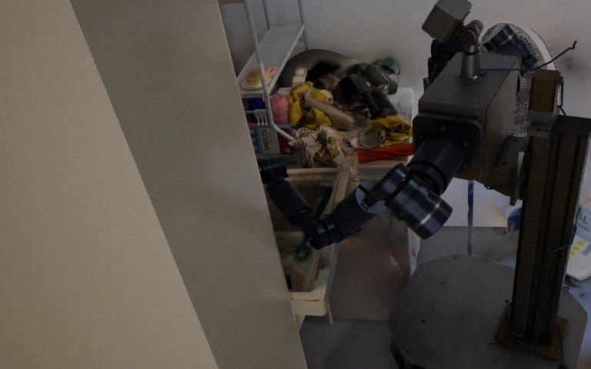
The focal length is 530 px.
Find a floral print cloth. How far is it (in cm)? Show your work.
Position in the image: (330, 151)
Opposite edges: (332, 165), (334, 130)
Size in the image = sqrt((334 - 332)^2 + (165 - 130)^2) = 35 px
True size: about 12.6 cm
Depth = focal length * true size / size in the image = 530 * 12.6 / 35 = 190.8 cm
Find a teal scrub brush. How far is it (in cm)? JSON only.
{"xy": [299, 250], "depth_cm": 183.8}
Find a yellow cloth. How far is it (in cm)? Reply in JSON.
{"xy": [292, 99], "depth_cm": 191.0}
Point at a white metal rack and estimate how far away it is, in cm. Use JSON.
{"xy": [272, 60], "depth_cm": 199.9}
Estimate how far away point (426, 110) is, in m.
1.298
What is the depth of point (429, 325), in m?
1.830
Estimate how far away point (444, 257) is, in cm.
207.3
